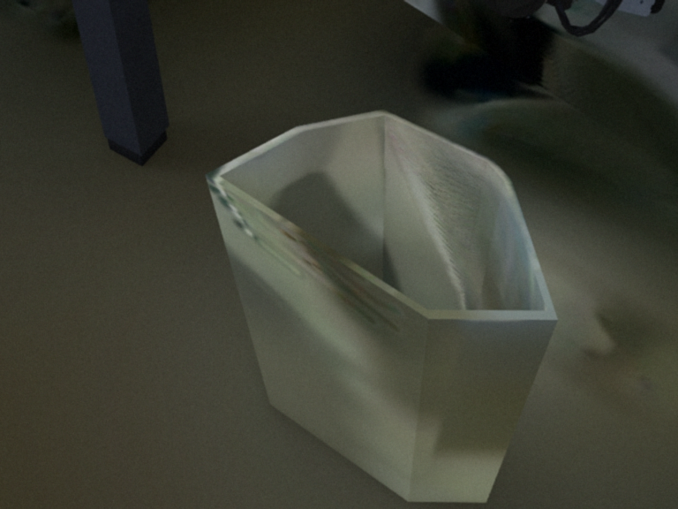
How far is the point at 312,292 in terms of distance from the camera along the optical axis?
89.1cm

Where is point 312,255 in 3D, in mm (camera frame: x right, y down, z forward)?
(-16, 1, 849)

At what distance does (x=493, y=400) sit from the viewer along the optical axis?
904 millimetres

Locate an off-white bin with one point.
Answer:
(385,280)

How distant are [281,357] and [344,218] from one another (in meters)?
0.12

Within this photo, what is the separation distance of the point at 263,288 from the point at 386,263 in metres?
0.12

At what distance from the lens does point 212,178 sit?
2.837ft

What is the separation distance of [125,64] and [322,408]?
1.092 ft

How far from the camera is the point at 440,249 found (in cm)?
96.9

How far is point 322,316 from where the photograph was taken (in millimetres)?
910

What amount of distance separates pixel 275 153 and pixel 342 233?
0.391 ft

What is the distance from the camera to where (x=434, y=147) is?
34.95 inches

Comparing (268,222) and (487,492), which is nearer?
(268,222)

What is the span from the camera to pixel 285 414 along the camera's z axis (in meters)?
1.11

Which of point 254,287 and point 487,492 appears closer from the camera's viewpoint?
point 254,287

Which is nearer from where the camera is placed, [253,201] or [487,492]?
[253,201]

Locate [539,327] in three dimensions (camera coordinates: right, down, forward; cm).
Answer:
(11.8, 4.3, 81.3)

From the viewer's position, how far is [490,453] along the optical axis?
0.98m
